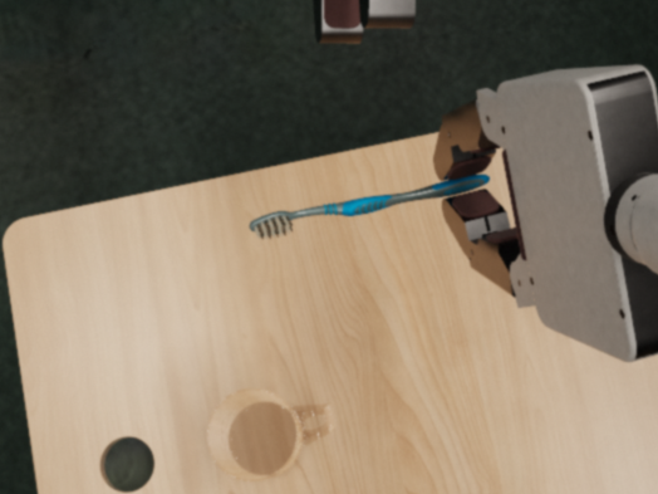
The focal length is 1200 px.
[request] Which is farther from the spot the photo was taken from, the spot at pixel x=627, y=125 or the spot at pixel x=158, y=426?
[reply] The spot at pixel x=158, y=426
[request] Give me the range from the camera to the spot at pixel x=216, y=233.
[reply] 44.7in
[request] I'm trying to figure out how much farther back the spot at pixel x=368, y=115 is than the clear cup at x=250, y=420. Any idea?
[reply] 28.5in
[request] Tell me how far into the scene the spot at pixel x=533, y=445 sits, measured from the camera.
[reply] 42.6in
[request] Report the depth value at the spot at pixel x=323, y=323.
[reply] 43.8in
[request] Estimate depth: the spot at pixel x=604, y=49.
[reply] 71.7in
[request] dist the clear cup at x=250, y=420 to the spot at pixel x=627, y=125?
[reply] 22.7in
